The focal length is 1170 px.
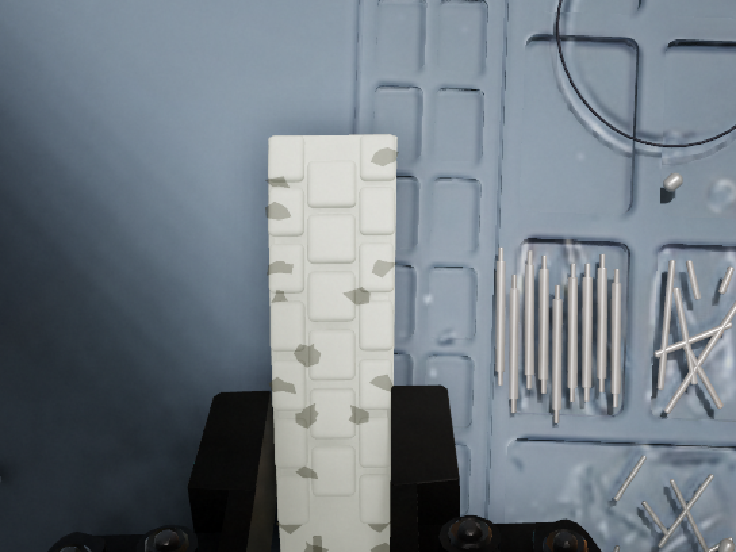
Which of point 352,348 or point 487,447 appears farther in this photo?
point 487,447

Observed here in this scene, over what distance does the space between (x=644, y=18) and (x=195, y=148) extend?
6.8cm

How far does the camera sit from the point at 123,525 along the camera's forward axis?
0.17m

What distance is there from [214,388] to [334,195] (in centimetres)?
3.7

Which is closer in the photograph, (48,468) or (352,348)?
(352,348)

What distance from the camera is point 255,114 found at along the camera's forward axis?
17.1cm

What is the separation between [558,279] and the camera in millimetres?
172

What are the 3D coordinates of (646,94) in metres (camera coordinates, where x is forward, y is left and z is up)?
(0.169, -0.040, 0.026)

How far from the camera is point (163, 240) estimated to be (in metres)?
0.17

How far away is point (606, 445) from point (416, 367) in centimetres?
3.1

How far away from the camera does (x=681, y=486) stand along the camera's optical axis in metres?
0.17

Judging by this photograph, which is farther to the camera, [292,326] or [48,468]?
[48,468]

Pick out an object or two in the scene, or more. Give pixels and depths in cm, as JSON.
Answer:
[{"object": "spring bar", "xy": [512, 375], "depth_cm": 16.9}]

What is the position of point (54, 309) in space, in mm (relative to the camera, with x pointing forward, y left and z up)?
(172, 46, -5)

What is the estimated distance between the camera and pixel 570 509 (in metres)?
0.17

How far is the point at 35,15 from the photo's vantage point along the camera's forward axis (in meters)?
0.17

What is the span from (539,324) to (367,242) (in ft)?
0.10

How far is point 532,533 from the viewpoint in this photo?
5.20 inches
